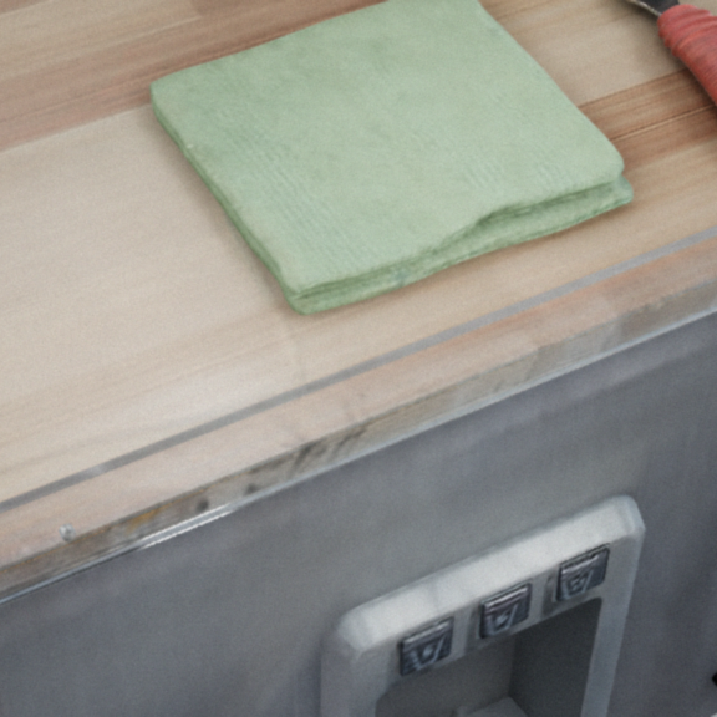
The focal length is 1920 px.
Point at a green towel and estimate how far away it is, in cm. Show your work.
Pixel: (432, 100)
Endpoints: (219, 203), (558, 87)
Size in the image = √((558 − 219)² + (203 − 87)²) = 358 px
Physical size ≈ 10.7 cm
Depth = focal length × physical size ÷ size in the image = 1920 × 10.7 ÷ 358 = 57.4 cm
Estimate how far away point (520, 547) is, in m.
0.604
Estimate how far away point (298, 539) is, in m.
0.548
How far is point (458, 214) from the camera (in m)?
0.525
